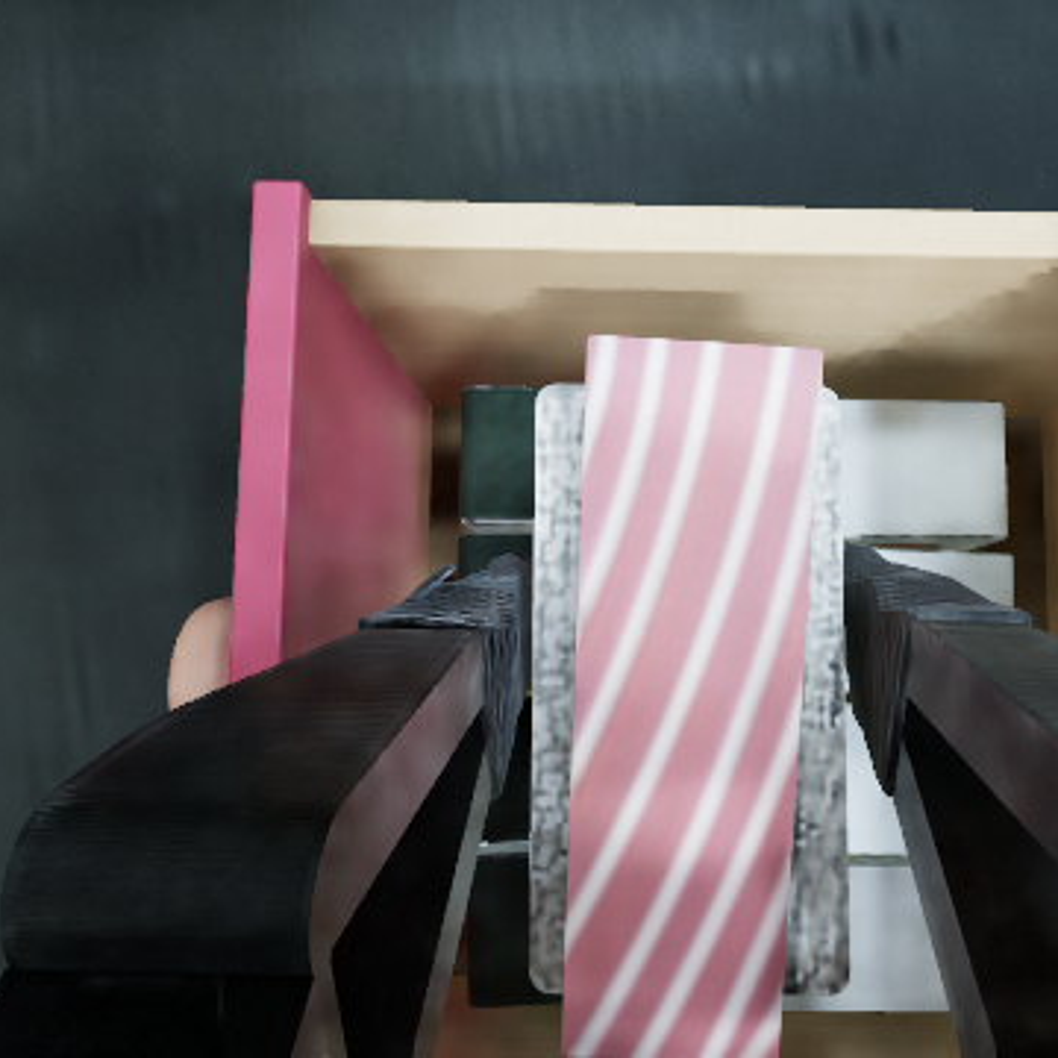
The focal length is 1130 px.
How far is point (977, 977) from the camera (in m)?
0.103
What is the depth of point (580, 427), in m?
0.134
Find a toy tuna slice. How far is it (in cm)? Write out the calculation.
Pixel: (680, 556)
Endpoints: (573, 695), (802, 704)
Apparent size = sqrt((802 - 573)**2 + (704 - 695)**2) = 229 px
Real size ~ 2.4 cm
Depth = focal length * real size / apparent size = 1130 * 2.4 / 229 = 11.8 cm
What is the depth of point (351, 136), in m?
0.232
